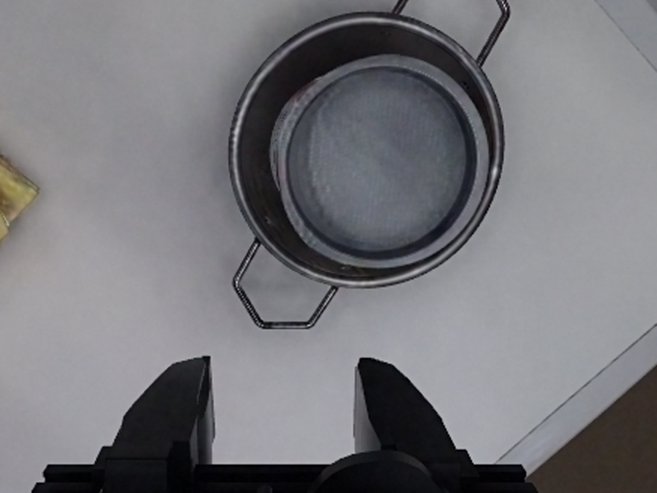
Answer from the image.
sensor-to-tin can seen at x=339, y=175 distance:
8.2 in
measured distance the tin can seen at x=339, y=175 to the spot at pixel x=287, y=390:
4.6 in
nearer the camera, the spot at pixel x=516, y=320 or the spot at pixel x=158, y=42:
the spot at pixel x=158, y=42
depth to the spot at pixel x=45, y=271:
10.4 in
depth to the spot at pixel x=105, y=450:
5.3 in
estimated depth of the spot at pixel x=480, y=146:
8.1 in
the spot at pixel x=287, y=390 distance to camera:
11.2 in
